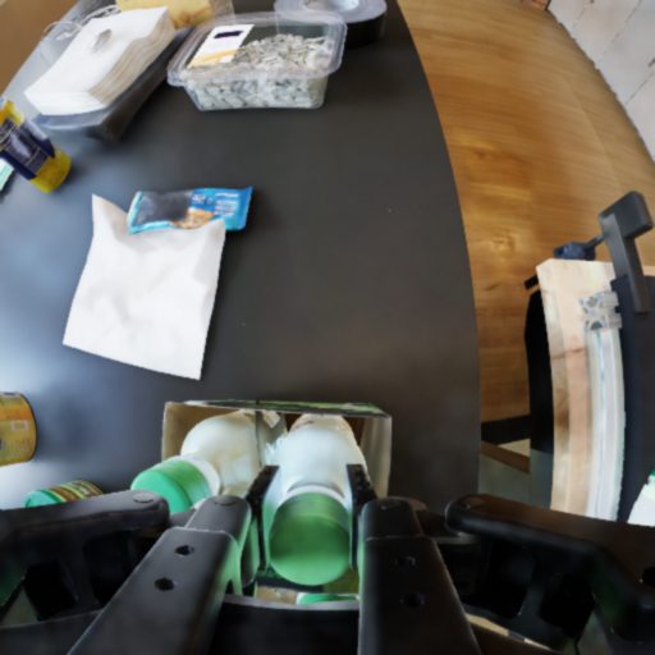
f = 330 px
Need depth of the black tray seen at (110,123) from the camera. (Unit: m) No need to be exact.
roughly 0.28 meters
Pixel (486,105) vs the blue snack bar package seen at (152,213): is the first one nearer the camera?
no
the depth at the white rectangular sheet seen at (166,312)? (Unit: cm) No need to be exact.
roughly 27 centimeters
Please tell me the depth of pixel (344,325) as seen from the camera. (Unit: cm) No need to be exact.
roughly 26 centimeters
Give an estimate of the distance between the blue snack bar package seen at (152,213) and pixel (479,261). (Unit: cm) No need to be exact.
roughly 105 centimeters
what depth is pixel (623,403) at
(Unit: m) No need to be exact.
roughly 0.22 meters
